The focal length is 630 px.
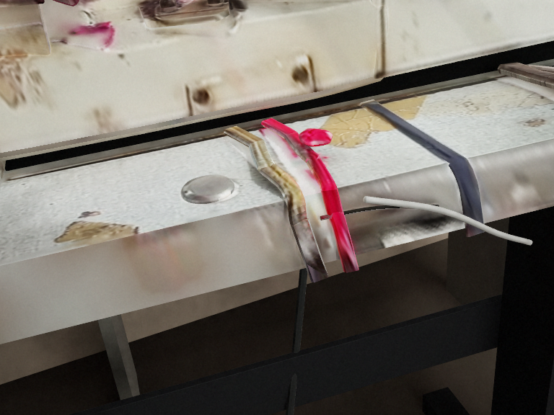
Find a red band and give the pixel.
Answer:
(348,252)

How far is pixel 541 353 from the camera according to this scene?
0.75m

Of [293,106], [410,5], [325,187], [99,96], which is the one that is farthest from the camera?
[293,106]

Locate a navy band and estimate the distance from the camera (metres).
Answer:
(467, 194), 0.313 metres

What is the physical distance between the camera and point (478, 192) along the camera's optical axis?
12.39 inches

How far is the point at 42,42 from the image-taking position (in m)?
0.31

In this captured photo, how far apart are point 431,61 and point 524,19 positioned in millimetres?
64

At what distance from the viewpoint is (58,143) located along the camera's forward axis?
0.33 m

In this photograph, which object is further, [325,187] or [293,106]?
[293,106]

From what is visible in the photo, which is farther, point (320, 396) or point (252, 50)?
point (320, 396)

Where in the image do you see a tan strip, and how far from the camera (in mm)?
(276, 178), 292 mm

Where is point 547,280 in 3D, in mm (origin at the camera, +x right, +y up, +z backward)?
(299, -81, -709)

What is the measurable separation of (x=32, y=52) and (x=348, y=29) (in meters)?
0.17

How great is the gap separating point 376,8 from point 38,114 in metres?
0.19

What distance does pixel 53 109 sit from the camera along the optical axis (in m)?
0.32

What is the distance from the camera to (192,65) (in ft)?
1.10

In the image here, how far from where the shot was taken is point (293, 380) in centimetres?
75.9

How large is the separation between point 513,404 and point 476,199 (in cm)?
62.3

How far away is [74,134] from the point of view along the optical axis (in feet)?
1.09

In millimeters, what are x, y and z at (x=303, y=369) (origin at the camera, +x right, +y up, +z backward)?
(32, -197, -759)
